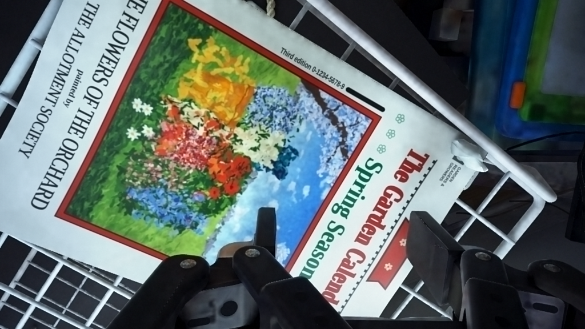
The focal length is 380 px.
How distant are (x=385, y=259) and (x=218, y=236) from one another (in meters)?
0.083

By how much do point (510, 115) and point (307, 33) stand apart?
36.0 centimetres

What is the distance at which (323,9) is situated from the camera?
15.4 centimetres

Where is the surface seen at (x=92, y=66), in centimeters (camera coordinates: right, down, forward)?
(-8.1, -4.0, 15.5)

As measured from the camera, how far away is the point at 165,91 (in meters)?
0.161

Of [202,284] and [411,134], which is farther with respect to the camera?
[411,134]

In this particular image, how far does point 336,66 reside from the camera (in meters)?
0.166

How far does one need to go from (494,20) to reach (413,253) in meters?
0.630

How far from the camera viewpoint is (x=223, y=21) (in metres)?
0.158

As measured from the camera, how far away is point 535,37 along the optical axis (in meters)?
0.591

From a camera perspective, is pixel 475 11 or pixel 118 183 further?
pixel 475 11

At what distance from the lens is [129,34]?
0.154 m

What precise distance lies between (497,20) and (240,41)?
0.626 metres

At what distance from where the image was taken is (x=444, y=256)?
131 mm

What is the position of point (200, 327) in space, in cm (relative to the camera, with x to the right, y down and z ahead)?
(-2.6, 4.7, 10.9)

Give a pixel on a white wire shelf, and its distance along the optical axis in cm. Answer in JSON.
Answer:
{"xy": [467, 152], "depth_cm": 17.4}

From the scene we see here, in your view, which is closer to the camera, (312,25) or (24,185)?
(24,185)

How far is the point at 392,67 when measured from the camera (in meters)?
0.162
